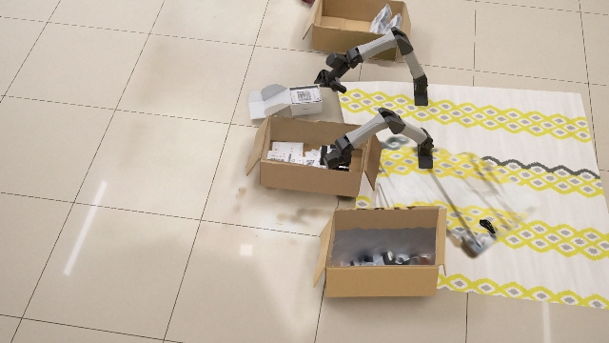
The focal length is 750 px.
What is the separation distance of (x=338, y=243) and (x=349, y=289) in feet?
0.761

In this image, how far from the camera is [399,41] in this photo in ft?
11.649

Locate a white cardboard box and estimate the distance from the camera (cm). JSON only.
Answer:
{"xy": [262, 109], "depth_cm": 385.6}

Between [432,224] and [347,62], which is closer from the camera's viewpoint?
[432,224]

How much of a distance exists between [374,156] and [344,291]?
72.0 cm

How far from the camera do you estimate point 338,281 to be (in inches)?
121.11

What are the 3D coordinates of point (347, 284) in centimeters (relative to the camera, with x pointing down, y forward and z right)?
(46.3, 308.5, 17.8)

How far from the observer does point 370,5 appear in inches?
164.82

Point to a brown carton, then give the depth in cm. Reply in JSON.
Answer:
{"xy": [304, 173], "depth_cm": 341.6}

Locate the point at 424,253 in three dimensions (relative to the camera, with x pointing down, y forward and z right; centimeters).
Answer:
(35.4, 323.6, 51.8)

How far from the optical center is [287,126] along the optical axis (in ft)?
11.907

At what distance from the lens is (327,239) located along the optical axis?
315.1 centimetres

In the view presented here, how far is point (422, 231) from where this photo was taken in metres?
3.303

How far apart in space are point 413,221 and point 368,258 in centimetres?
26.5

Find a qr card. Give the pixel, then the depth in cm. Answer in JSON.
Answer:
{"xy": [292, 149], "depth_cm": 367.3}

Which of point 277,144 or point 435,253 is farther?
point 277,144

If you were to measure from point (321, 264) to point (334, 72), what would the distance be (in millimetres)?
1020

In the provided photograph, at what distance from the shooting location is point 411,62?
3.709 meters

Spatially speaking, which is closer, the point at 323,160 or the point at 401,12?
the point at 323,160

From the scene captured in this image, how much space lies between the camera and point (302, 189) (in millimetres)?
3473
